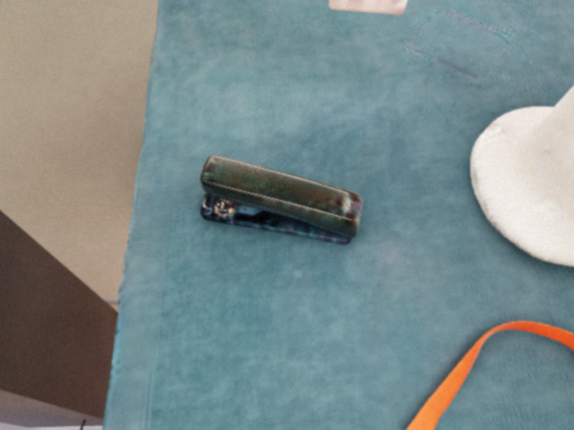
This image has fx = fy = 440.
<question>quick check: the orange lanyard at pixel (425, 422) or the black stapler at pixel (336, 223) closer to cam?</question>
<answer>The orange lanyard.</answer>
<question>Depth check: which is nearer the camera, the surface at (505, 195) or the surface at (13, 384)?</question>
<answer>The surface at (505, 195).</answer>
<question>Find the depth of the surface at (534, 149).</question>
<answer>32.3 centimetres.</answer>
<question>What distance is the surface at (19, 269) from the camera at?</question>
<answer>42.5 centimetres.</answer>
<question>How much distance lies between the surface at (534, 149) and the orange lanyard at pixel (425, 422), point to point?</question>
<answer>20.8 centimetres.</answer>
